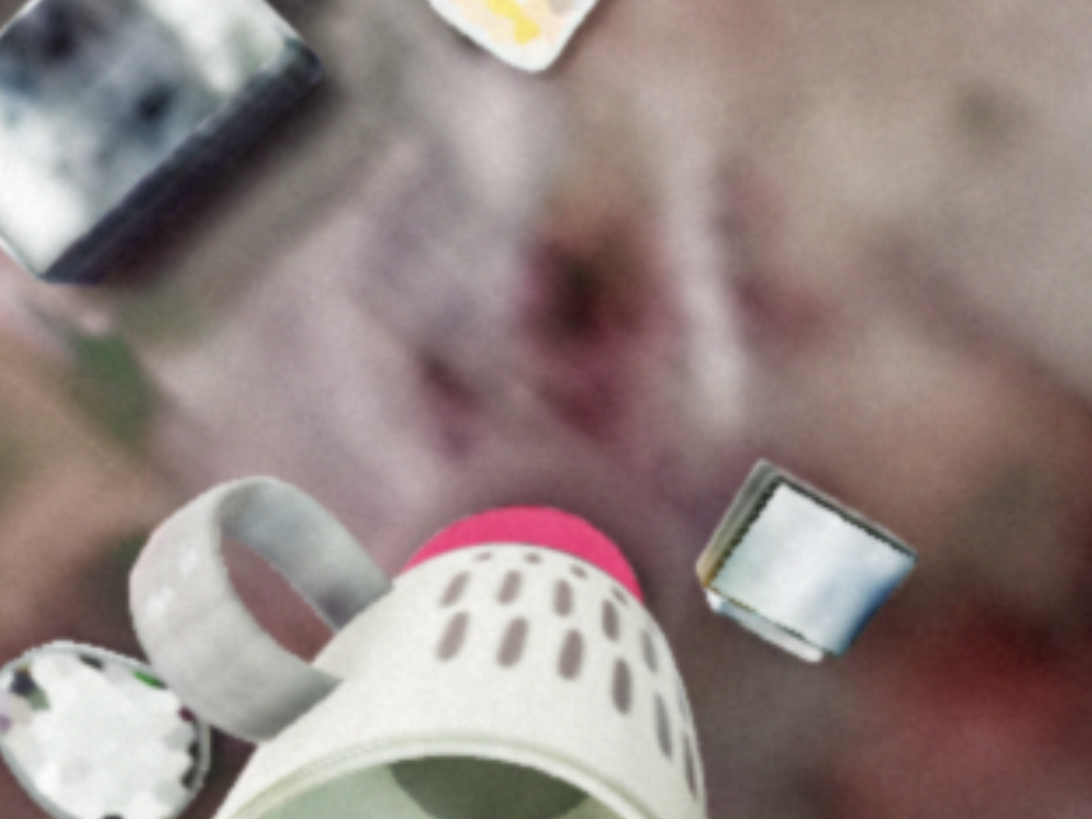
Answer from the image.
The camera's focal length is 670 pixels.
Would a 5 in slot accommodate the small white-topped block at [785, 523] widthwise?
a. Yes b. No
a. Yes
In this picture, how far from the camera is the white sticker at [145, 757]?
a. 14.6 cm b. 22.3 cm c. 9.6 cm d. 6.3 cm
b. 22.3 cm
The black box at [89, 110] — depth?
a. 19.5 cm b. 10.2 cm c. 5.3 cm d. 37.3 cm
a. 19.5 cm
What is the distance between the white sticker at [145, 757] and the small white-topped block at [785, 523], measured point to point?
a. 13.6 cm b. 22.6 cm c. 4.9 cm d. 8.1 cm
b. 22.6 cm
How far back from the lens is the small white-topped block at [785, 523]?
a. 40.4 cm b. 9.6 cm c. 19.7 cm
c. 19.7 cm
